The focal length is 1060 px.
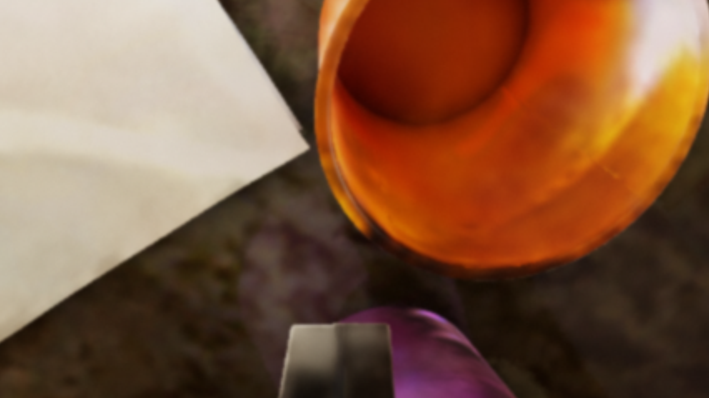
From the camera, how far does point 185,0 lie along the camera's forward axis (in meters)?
0.274

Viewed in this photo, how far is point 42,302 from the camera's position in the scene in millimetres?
296

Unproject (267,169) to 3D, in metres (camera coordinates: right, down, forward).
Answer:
(-0.024, -0.008, 0.290)

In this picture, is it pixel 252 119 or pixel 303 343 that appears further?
pixel 252 119

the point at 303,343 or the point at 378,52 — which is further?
the point at 378,52

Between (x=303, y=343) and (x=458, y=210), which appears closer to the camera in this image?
(x=303, y=343)

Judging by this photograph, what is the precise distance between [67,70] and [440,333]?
0.123m

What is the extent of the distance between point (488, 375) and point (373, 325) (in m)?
0.158

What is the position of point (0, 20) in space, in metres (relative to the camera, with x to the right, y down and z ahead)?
(-0.090, -0.045, 0.270)

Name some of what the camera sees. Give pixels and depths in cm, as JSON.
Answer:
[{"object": "orange cup", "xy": [568, 107], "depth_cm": 26.1}]

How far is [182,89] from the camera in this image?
281mm

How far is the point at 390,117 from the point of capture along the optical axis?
292 millimetres

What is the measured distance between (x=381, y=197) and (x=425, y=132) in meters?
0.057

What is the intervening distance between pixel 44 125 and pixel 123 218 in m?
0.033

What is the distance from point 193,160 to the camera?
287 mm

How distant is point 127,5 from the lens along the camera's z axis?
0.897 feet

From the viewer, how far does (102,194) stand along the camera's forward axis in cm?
28.8

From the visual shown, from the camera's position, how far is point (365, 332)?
4.77 inches
